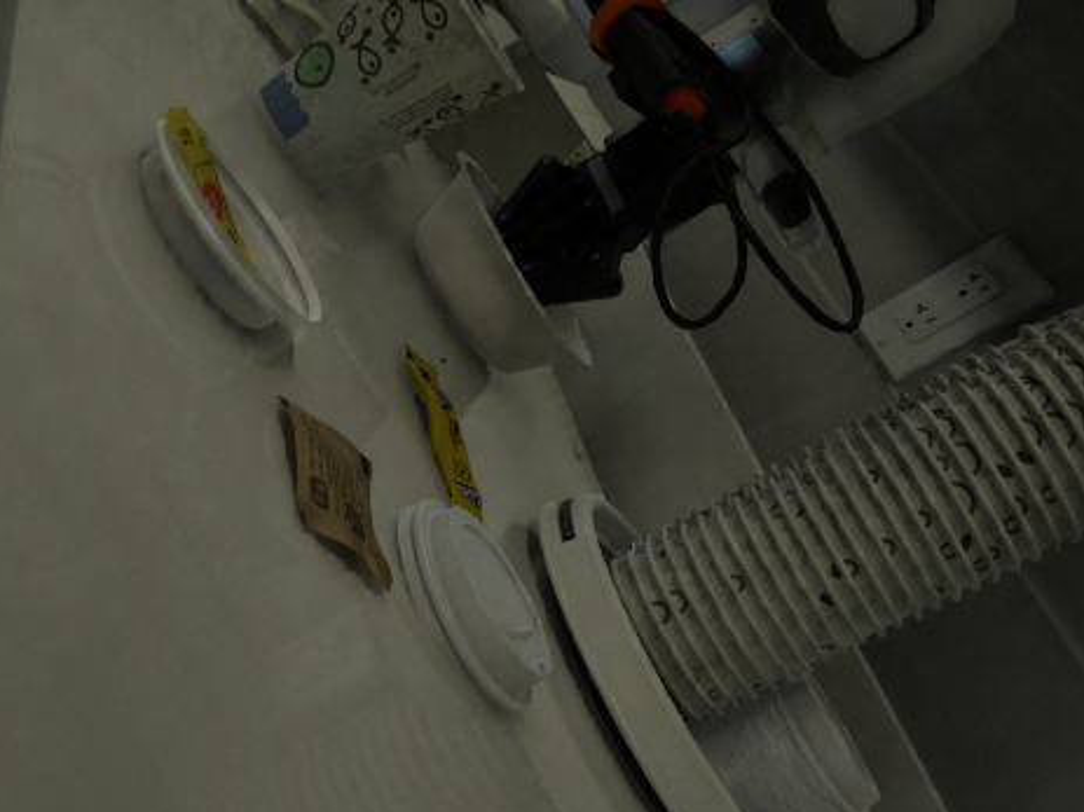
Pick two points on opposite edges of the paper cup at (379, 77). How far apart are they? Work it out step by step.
Actual size ≈ 7.1 cm
Endpoints: (347, 9), (411, 142)
Size in the image = √((411 − 347)² + (142 − 9)²) = 148 px
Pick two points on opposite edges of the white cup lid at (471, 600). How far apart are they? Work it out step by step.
Actual size ≈ 8.9 cm
Endpoints: (422, 501), (526, 710)
Size in the image = √((526 − 422)² + (710 − 501)²) = 233 px
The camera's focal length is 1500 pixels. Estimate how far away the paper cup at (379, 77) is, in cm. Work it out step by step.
Distance = focal length × actual size / size in the image = 1500 × 7.1 / 148 = 72.0 cm
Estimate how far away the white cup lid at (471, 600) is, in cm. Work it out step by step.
Distance = focal length × actual size / size in the image = 1500 × 8.9 / 233 = 57.3 cm
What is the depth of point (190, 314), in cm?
49.4
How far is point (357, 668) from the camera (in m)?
0.45
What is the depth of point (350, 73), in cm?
71.7
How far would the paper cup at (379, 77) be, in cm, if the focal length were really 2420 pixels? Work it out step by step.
Distance = focal length × actual size / size in the image = 2420 × 7.1 / 148 = 116.1 cm
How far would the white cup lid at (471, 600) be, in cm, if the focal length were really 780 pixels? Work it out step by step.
Distance = focal length × actual size / size in the image = 780 × 8.9 / 233 = 29.8 cm
